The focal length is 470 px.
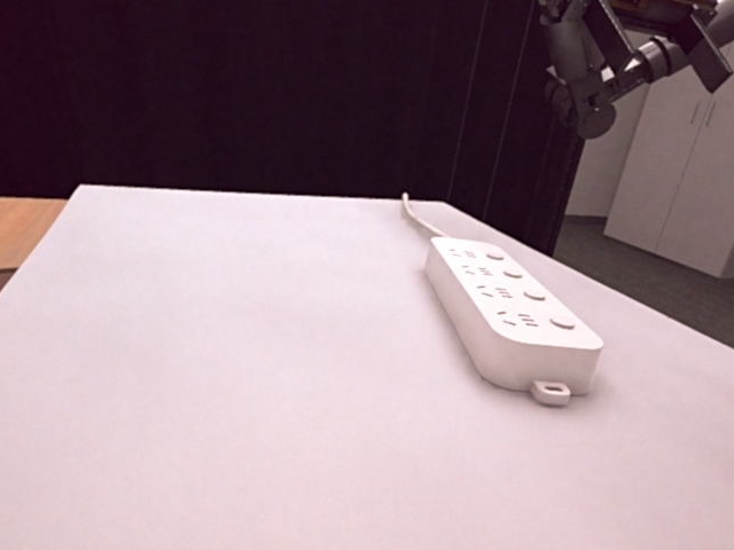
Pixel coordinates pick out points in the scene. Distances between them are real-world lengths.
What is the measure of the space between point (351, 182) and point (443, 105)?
1.243ft

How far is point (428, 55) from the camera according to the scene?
1425 mm

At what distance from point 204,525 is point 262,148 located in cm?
134.9

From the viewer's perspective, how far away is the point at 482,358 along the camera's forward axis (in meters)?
0.275

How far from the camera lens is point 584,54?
686 mm

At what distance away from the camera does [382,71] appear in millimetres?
1417

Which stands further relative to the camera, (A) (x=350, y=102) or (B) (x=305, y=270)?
(A) (x=350, y=102)

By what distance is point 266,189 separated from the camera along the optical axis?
146.3 cm

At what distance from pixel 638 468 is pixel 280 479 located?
0.540 ft

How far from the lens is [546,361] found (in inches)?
10.27

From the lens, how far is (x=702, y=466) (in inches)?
8.95

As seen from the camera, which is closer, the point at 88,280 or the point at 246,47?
the point at 88,280

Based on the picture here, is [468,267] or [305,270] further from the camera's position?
[305,270]

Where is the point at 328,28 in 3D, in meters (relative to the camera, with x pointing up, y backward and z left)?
(0.686, -1.306, 0.107)

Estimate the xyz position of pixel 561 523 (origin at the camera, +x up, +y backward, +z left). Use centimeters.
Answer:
(-9.6, -18.3, -7.5)

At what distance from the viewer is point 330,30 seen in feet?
4.290

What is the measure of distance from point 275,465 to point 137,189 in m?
0.492

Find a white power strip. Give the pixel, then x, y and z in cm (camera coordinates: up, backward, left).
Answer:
(484, 304), at (-1.9, -30.1, -7.5)
